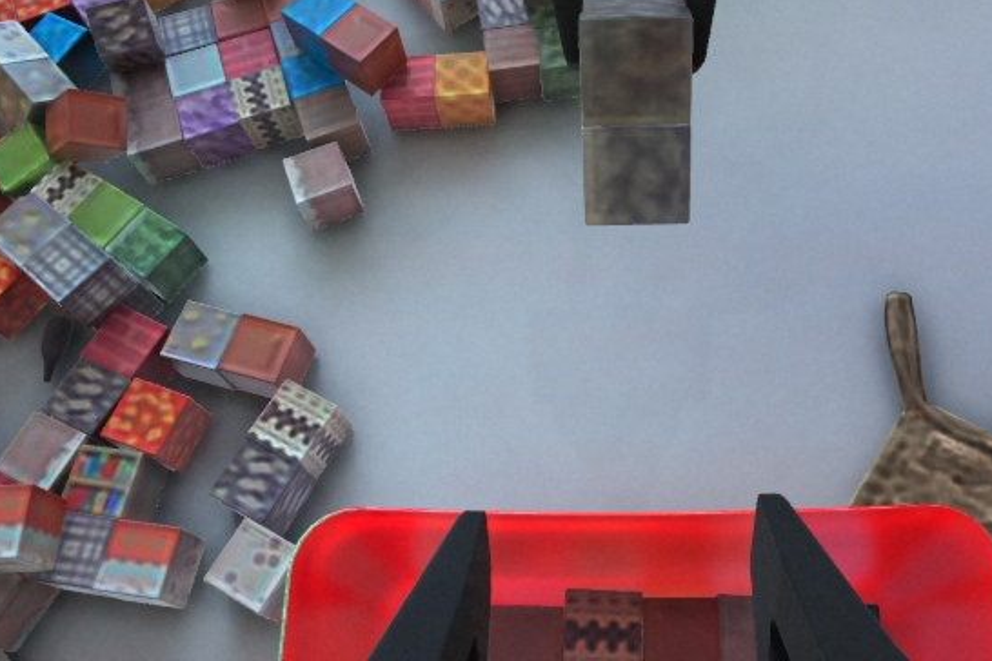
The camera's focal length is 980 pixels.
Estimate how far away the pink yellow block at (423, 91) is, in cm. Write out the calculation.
Actual size ≈ 4.2 cm
Endpoints: (379, 94), (492, 87)
Apparent size = √((492 − 379)² + (94 − 87)²) = 113 px
Distance from the camera = focal length × actual size ÷ apparent size = 980 × 4.2 ÷ 113 = 36.4 cm
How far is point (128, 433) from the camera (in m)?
0.30
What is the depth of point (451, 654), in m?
0.10
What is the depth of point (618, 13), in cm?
17.4
